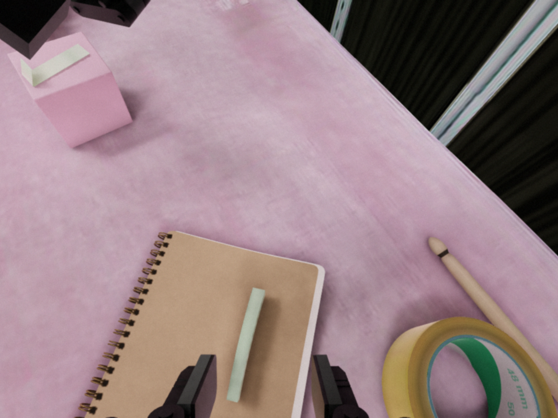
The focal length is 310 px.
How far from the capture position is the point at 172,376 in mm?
231

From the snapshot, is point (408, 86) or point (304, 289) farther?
point (408, 86)

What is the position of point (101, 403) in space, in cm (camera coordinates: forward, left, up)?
(22.0, 12.4, -13.6)

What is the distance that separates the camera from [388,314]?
0.279m

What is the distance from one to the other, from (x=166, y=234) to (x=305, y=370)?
163 millimetres

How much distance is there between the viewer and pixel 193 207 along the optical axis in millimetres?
309

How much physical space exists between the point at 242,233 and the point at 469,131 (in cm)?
63.8

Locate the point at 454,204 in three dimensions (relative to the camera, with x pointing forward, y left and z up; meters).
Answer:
(0.341, -0.190, 0.006)

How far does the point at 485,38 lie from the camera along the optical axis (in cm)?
59.9

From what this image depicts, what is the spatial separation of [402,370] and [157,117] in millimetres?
341

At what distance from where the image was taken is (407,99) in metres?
0.823

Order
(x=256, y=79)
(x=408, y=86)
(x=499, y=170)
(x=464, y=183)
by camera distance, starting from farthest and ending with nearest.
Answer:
(x=408, y=86) → (x=499, y=170) → (x=256, y=79) → (x=464, y=183)

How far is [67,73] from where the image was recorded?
11.22 inches

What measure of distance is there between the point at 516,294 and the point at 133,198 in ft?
1.245

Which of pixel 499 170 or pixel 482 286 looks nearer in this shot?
pixel 482 286

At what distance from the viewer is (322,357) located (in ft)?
0.476

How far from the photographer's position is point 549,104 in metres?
0.533
